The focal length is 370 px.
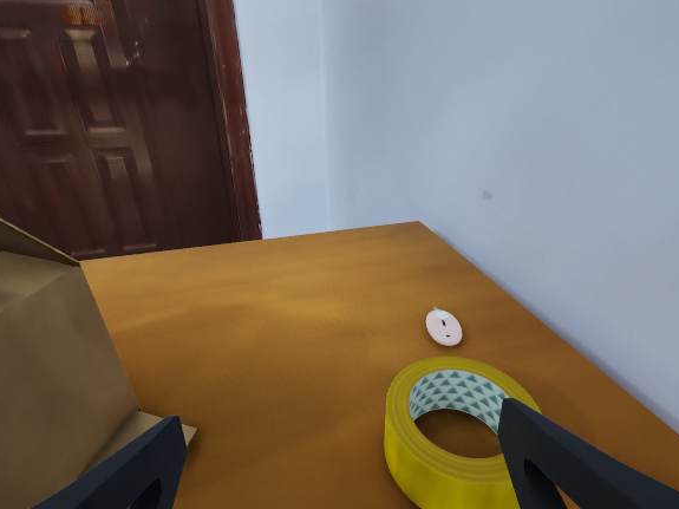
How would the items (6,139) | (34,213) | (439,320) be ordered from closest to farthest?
(439,320)
(6,139)
(34,213)

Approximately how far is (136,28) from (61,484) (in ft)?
5.146

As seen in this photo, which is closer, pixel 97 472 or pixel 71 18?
pixel 97 472

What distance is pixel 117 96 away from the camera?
1.437 m

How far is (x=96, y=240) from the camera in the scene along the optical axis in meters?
1.637

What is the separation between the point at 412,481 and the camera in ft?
0.791

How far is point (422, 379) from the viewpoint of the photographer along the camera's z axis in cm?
29.1

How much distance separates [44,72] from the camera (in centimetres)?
135.2

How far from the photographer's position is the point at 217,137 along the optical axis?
5.213 feet

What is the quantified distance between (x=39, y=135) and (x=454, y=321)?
1.676 m

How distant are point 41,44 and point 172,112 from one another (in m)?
0.434

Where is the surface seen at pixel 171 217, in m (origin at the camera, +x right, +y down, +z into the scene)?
(-0.731, -0.161, 1.679)

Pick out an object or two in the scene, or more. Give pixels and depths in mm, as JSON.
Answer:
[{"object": "small pale box cutter", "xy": [445, 327], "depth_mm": 399}, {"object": "dark red wooden door", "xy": [247, 204], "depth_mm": 1560}]

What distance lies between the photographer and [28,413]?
8.86 inches

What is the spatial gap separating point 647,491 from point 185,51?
1708 millimetres

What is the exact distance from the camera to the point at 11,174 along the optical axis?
1.455m

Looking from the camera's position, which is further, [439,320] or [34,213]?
[34,213]

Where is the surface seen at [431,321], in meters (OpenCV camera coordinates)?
(0.103, 0.074, 0.410)
